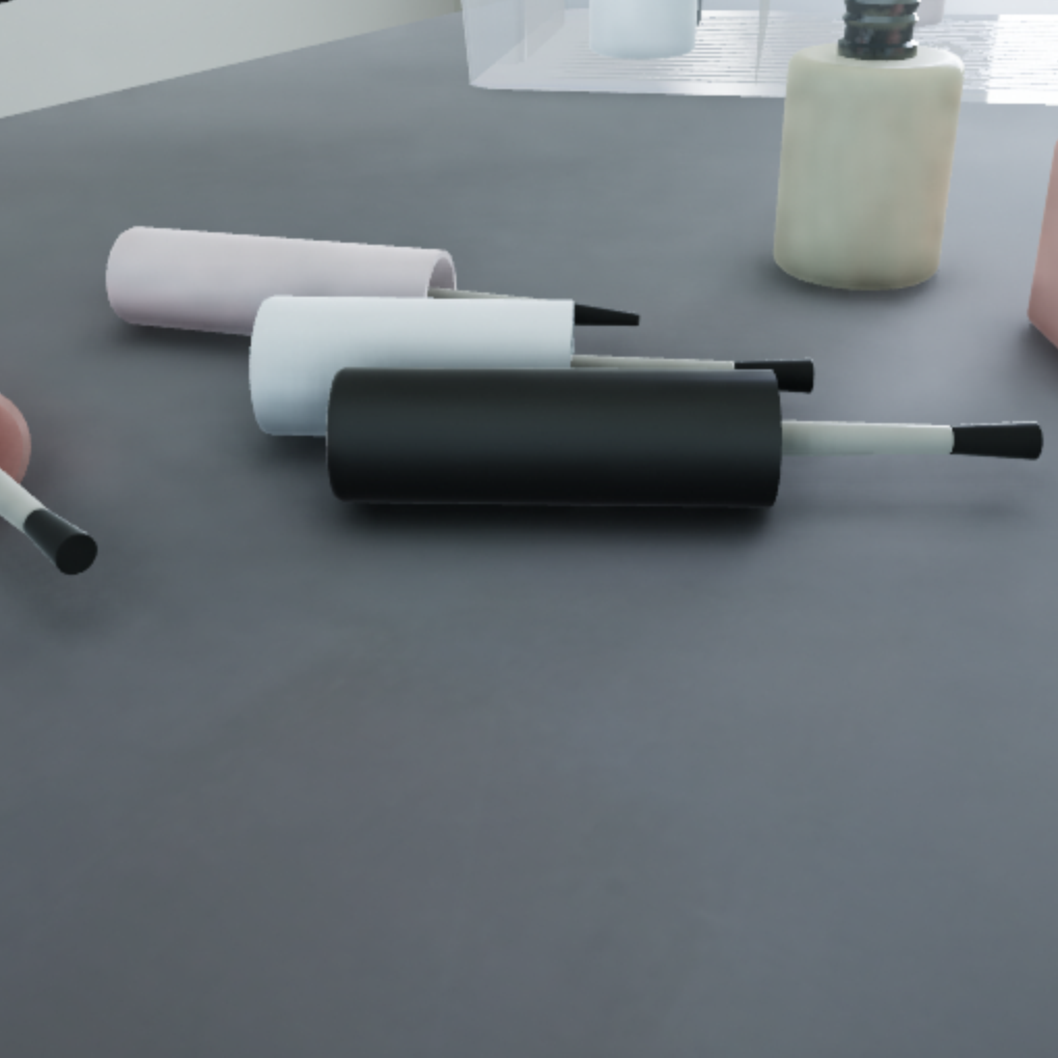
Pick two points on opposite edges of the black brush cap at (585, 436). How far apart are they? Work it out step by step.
True span ≈ 8.3 cm
Endpoints: (326, 434), (1043, 441)
Span in pixels = sqrt((1043 - 326)^2 + (441 - 434)^2) = 717 px
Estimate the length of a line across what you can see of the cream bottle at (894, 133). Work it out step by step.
True span ≈ 2.8 cm
Endpoints: (784, 121), (956, 141)
Span in pixels = sqrt((956 - 784)^2 + (141 - 121)^2) = 173 px
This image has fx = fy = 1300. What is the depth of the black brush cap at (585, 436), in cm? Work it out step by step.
Depth = focal length * true span / span in pixels = 1300 * 8.3 / 717 = 15.0 cm
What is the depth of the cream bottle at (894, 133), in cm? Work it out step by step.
Depth = focal length * true span / span in pixels = 1300 * 2.8 / 173 = 21.0 cm
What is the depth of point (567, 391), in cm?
15.0
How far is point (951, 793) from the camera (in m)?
0.112
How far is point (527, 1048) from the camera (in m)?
0.089
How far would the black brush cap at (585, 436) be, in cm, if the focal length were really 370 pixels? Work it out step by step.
Depth = focal length * true span / span in pixels = 370 * 8.3 / 717 = 4.3 cm
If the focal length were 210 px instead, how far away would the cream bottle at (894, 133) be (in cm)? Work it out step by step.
Depth = focal length * true span / span in pixels = 210 * 2.8 / 173 = 3.4 cm
